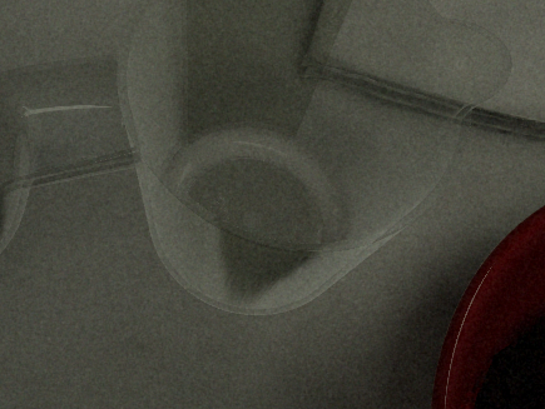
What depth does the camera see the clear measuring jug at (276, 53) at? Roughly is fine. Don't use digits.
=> eight inches
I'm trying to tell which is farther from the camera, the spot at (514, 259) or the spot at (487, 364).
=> the spot at (487, 364)
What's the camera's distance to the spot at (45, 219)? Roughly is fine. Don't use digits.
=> nine inches
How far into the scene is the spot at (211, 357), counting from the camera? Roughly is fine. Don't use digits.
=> nine inches
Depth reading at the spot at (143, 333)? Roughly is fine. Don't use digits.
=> nine inches
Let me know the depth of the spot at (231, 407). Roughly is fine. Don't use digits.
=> eight inches
